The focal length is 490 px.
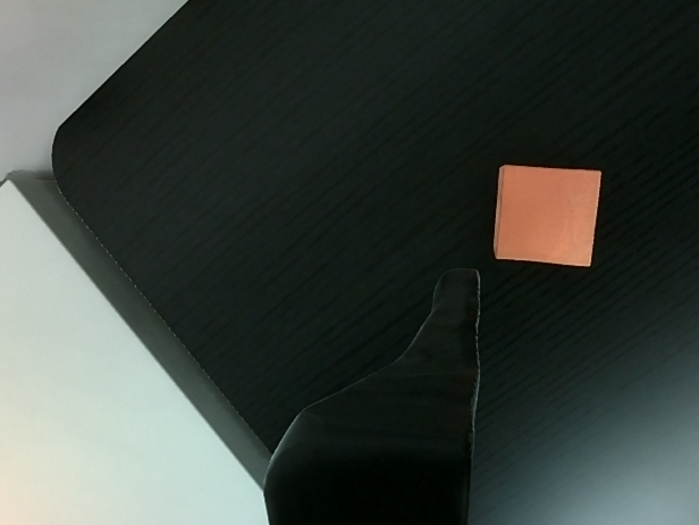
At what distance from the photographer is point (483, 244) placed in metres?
0.207

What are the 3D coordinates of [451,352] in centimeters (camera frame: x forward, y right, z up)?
(7.8, 1.7, -1.5)

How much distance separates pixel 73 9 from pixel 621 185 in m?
0.223

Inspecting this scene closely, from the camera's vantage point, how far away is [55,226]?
0.836ft

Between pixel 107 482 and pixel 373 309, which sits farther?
pixel 107 482

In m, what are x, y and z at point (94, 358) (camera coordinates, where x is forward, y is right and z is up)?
(0.255, -0.119, -0.045)

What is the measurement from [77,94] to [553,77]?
210 mm

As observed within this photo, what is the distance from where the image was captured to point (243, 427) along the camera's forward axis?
0.860ft

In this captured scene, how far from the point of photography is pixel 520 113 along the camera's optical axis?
195 mm

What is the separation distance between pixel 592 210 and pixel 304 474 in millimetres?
147

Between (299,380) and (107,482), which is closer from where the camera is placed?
(299,380)

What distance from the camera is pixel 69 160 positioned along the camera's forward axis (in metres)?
0.251

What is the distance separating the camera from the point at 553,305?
203mm

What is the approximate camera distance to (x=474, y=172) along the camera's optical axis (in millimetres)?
203

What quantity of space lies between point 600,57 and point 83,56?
0.214m

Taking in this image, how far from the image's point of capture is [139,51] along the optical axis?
23.4 cm
